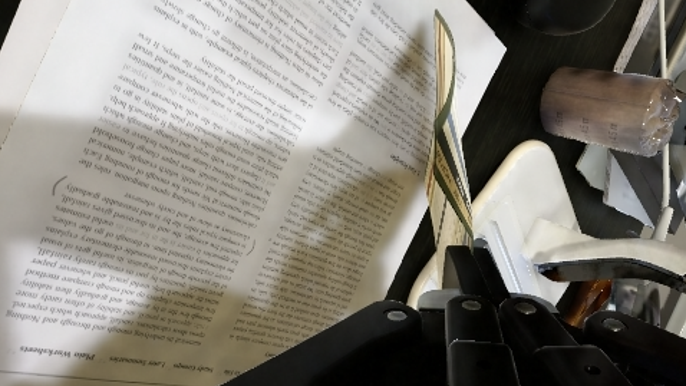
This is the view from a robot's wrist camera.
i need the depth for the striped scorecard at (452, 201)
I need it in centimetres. 15.0 centimeters
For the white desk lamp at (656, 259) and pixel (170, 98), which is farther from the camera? the white desk lamp at (656, 259)
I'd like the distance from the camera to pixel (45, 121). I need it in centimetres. 18.7 centimeters
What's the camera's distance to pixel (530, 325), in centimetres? 11.5 centimeters
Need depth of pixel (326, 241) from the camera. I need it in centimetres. 28.2 centimeters
